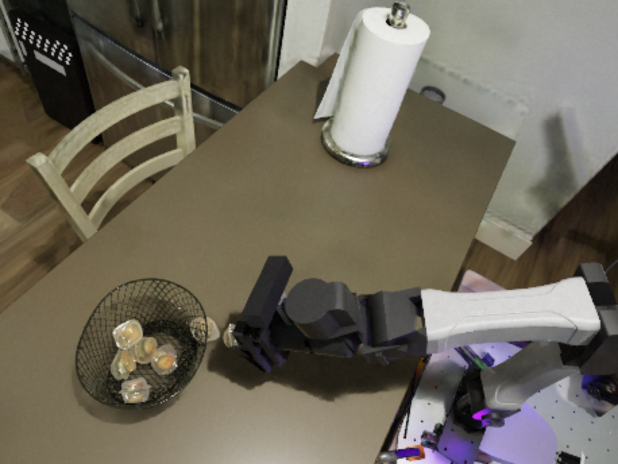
**Question:** Say whether the cream wooden chair @ (x=46, y=176) is located less than 120 cm from the camera that shot this.
**Answer:** Yes.

**Question:** Say whether the black wire mesh basket @ (x=115, y=398) is located less than 200 cm from the camera that shot this.
**Answer:** Yes.

**Question:** Say whether the white paper towel roll @ (x=377, y=50) is located less than 50 cm from the camera that shot this.
**Answer:** No.

**Question:** Say whether the surface at (x=532, y=447) is located less than 200 cm from the camera that shot this.
**Answer:** Yes.

**Question:** Say whether the surface at (x=482, y=50) is located less than 300 cm from the camera that shot this.
**Answer:** Yes.

